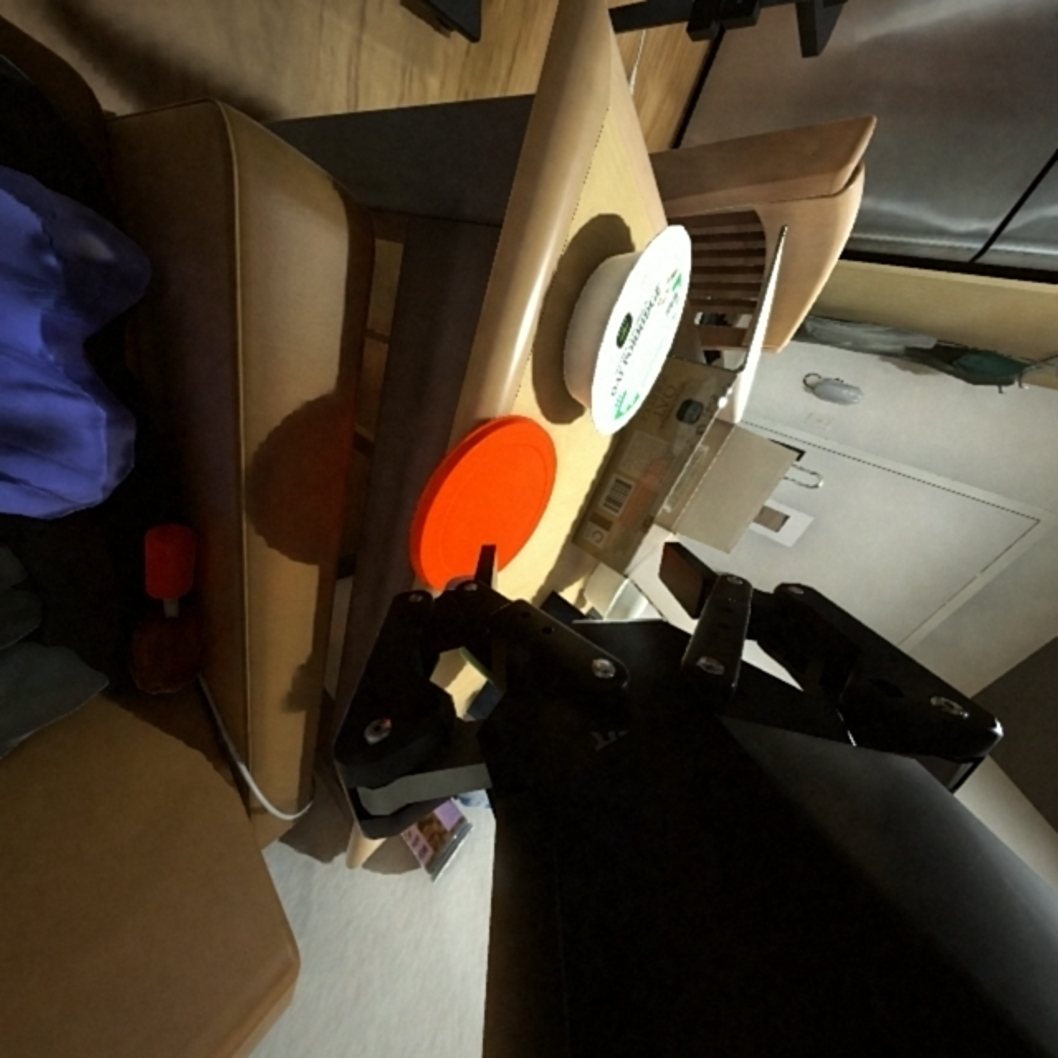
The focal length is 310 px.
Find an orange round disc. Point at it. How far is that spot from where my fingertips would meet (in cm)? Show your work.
Where the fingertips would meet: pixel (578, 550), depth ≈ 17.4 cm
Orange round disc: pixel (506, 513), depth ≈ 26.9 cm
Forward = object depth - fingertip depth = 26.9 - 17.4 = 9.5 cm
Right of the fingertips ≈ -4.5 cm
Down from the fingertips ≈ -2.5 cm
Straight-line distance = √(forward² + right² + down²) = √(9.5² + (-4.5)² + (-2.5)²) = 10.8 cm
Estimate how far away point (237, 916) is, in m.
0.297
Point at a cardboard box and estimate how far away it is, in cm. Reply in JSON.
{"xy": [670, 424], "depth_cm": 38.6}
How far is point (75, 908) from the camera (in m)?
0.257
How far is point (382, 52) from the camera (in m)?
0.602
